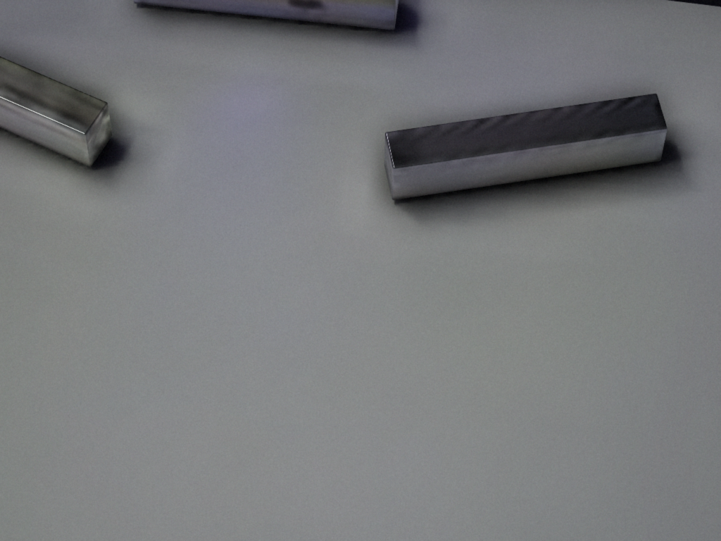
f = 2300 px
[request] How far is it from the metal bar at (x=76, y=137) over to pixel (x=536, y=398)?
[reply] Estimated: 11.0cm.
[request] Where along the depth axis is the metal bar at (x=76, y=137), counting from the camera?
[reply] I'd estimate 47.8cm.
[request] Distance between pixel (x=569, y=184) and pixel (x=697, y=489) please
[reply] About 7.4cm apart.
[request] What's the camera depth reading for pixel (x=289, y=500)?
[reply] Estimated at 44.7cm.
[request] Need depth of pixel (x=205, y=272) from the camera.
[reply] 47.4cm or so.
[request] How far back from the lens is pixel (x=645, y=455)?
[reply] I'd say 45.3cm.
